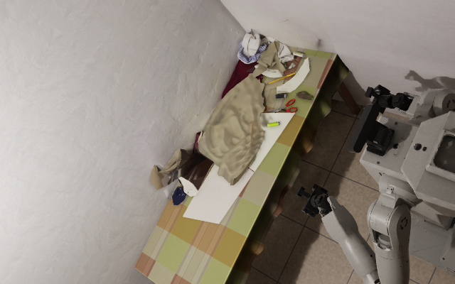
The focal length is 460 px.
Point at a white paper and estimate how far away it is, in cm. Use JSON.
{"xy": [268, 142], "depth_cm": 248.4}
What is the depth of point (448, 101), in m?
1.568
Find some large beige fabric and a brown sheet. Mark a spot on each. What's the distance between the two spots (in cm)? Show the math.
Large beige fabric: at (240, 135), depth ≈ 257.6 cm
Brown sheet: at (184, 163), depth ≈ 260.5 cm
Offset in the image plane ≈ 35.5 cm
Depth offset = 260.5 - 257.6 = 2.9 cm
Distance = sqrt(offset in the image plane^2 + depth offset^2) = sqrt(35.5^2 + 2.9^2) = 35.6 cm
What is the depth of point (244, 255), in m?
2.410
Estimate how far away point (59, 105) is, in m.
1.921
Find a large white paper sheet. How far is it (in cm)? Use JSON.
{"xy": [200, 207], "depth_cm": 255.7}
